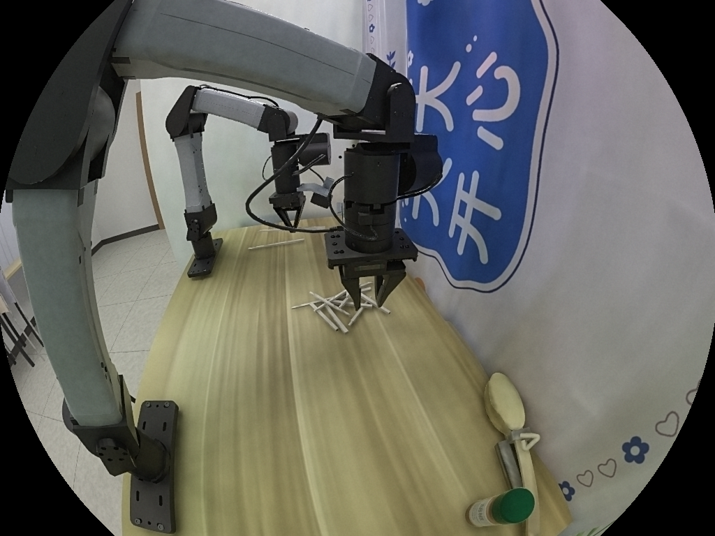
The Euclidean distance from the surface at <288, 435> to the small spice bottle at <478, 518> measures 25 cm.
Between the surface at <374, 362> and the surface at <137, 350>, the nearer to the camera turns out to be the surface at <374, 362>.
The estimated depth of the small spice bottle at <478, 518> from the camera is 14 cm.
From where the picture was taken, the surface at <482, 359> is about 35 cm away.
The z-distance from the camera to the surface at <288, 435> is 26 cm.
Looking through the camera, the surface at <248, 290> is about 52 cm away.
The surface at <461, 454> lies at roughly 23 cm from the camera.
